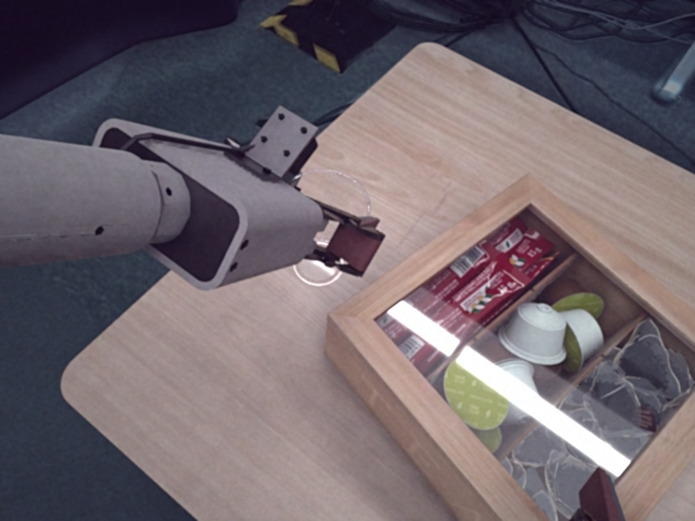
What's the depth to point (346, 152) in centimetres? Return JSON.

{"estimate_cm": 55.8}

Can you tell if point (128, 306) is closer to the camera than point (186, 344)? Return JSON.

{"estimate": false}

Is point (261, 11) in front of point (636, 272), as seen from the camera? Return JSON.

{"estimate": false}

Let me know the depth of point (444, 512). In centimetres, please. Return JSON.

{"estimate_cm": 37.9}

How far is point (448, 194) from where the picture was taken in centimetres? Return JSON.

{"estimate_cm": 53.9}

